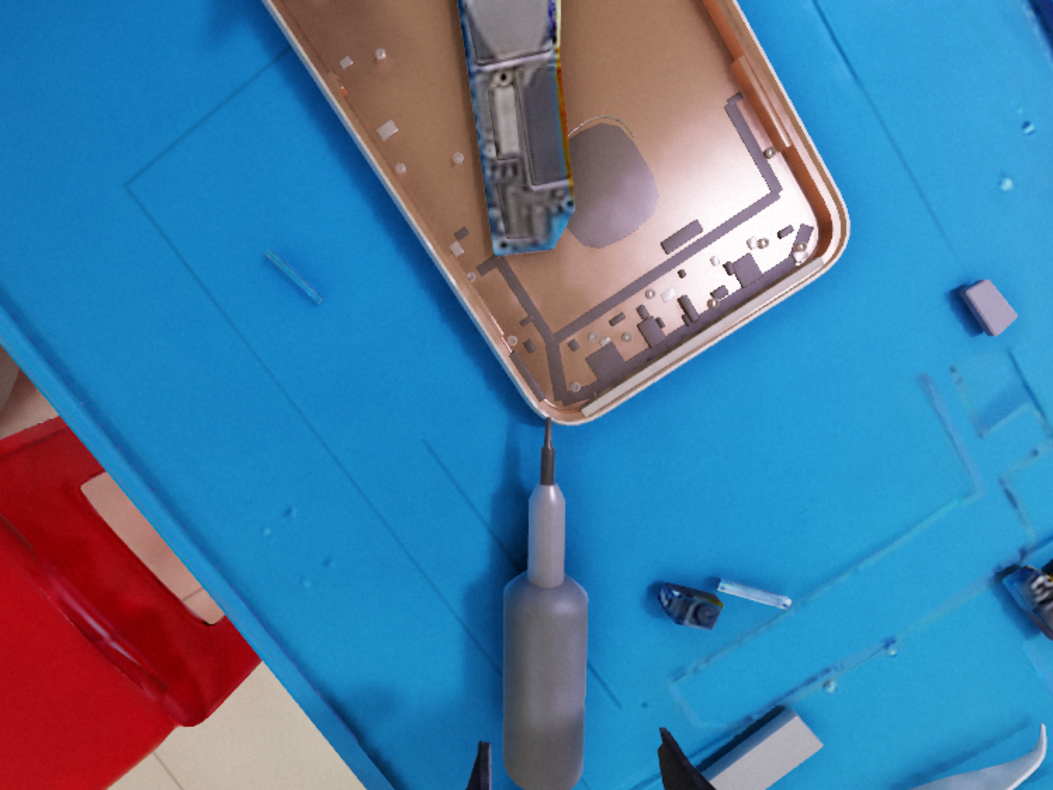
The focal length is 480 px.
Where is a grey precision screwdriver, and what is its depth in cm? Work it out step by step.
Pixel: (530, 681)
Endpoints: (503, 602), (587, 603)
Span in pixels = sqrt((587 - 503)^2 + (603 - 602)^2) = 84 px
Physical span: about 1.7 cm
Depth = focal length * physical span / span in pixels = 480 * 1.7 / 84 = 9.7 cm
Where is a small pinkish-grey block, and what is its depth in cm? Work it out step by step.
Pixel: (984, 295)
Endpoints: (970, 284), (1004, 328)
Span in pixels = sqrt((1004 - 970)^2 + (328 - 284)^2) = 56 px
Physical span: about 1.2 cm
Depth = focal length * physical span / span in pixels = 480 * 1.2 / 56 = 10.3 cm
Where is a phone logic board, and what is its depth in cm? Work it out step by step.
Pixel: (530, 87)
Endpoints: (474, 118), (564, 113)
Span in pixels = sqrt((564 - 474)^2 + (118 - 113)^2) = 90 px
Physical span: about 1.8 cm
Depth = focal length * physical span / span in pixels = 480 * 1.8 / 90 = 9.6 cm
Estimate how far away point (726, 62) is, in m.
0.097
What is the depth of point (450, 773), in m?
0.121
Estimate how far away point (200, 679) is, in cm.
33.8
